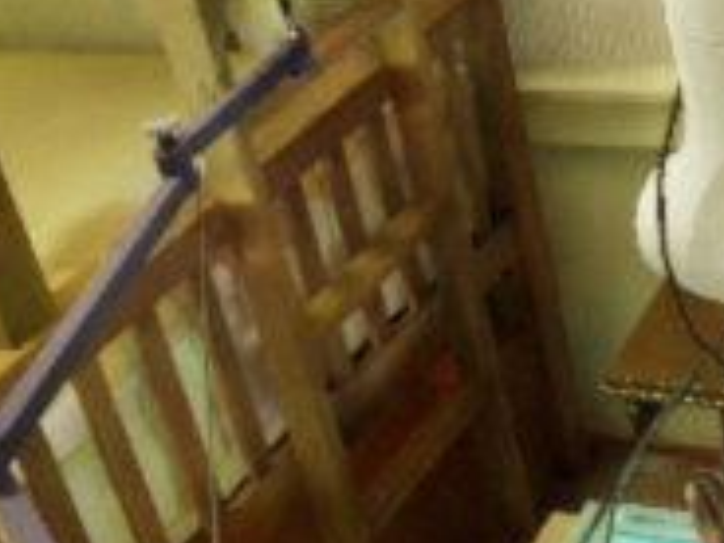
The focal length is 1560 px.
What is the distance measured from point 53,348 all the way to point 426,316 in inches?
44.47

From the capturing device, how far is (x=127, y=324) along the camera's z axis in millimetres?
1736

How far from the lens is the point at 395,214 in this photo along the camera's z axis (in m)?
2.17

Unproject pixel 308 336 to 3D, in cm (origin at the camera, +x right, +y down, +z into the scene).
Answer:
(-6.3, 7.8, 187.1)

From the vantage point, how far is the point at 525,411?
2.60 m

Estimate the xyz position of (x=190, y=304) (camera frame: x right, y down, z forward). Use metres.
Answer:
(-0.199, 0.040, 1.844)

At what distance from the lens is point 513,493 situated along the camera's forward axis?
2.37 meters

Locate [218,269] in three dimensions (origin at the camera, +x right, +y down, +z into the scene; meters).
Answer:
(-0.174, -0.002, 1.917)

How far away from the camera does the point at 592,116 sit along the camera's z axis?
7.927 ft

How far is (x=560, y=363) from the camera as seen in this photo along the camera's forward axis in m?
2.63

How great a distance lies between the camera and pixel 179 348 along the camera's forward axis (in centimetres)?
187.0

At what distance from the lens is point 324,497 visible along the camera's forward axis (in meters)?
1.99

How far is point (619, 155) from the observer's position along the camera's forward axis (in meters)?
2.45
